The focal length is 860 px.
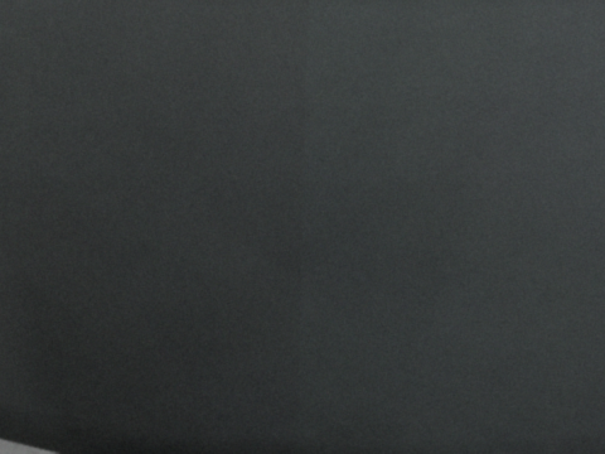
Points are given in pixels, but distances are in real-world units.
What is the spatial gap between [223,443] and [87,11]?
0.015 meters

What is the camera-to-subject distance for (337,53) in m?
0.023

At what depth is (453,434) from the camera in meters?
0.029

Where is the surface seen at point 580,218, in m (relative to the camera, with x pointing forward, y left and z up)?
(0.025, -0.008, 0.000)

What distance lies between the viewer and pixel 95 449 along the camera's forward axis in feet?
0.103

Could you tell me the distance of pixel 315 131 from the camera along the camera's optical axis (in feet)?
0.078

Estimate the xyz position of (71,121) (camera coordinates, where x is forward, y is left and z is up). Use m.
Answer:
(0.025, 0.007, 0.003)

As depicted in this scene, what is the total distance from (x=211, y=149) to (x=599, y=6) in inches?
0.44

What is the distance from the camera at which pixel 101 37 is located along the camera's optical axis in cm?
2.3

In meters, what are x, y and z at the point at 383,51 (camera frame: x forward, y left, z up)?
(0.023, -0.002, 0.005)

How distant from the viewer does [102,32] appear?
0.023 m

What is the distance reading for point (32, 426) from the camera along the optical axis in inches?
1.24

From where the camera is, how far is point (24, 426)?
32mm

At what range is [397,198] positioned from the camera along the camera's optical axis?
2.5 cm
